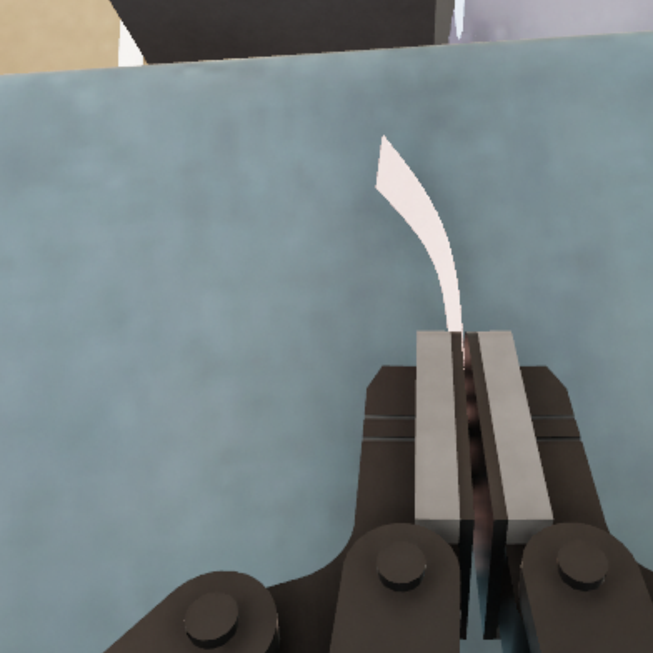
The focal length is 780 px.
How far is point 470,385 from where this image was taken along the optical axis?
0.364 ft

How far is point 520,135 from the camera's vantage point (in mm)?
194

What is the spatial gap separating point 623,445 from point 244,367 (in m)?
0.089

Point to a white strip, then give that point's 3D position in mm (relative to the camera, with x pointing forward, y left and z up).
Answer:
[432,237], at (135, -18, 15)

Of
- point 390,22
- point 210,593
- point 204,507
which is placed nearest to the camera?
point 210,593

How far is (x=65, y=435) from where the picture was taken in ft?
0.623

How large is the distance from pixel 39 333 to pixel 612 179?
14.5 centimetres

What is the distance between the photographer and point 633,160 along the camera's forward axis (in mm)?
189

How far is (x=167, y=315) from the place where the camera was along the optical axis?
7.62 inches

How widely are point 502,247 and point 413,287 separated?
0.024 meters

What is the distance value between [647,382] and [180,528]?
0.110 metres

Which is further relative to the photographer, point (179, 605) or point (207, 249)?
point (207, 249)

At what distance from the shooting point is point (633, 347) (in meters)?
0.180

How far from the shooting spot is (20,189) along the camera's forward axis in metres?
0.205

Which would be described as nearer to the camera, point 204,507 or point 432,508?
point 432,508

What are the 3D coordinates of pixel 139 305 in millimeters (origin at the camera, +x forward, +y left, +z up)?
(195, 45, 5)

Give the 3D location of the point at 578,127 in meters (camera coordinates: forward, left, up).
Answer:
(0.193, -0.065, 0.051)

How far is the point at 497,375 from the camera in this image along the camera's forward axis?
107 mm
